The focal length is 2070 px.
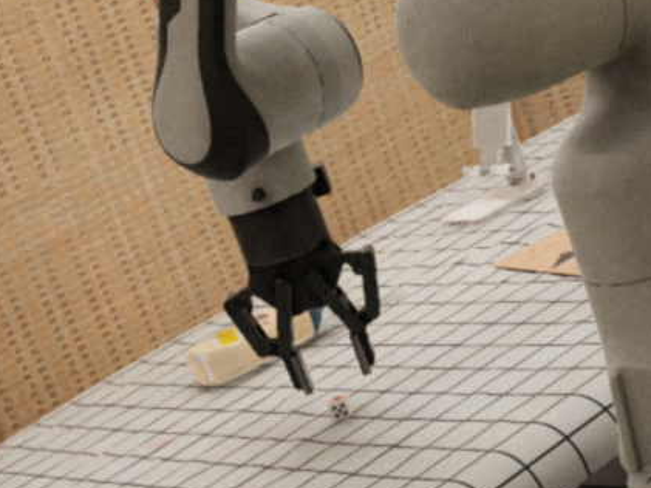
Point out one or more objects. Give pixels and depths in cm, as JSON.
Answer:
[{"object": "white phone stand", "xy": [497, 144], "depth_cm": 229.5}]

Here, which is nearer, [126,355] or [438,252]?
[438,252]

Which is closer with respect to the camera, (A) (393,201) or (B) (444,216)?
(B) (444,216)

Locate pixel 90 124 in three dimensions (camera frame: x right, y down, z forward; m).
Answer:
(-0.283, -0.144, 2.501)

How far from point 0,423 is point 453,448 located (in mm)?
909

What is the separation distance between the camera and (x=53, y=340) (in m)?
2.438

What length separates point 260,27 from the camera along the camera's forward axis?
160.9 centimetres

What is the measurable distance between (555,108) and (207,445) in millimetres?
1349

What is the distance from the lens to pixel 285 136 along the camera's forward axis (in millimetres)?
1593

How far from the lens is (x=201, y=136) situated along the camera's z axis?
1550mm

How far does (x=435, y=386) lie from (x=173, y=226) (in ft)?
2.851

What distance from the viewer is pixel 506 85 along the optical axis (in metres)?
1.302

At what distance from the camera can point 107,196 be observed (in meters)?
2.510

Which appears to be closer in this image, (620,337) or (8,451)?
(620,337)

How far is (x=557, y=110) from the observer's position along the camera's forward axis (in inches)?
120.15

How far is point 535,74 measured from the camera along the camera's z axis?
1.305m

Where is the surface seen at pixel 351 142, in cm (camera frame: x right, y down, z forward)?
(3.6, -13.8, 281.9)

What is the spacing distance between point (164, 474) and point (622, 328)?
1.848ft
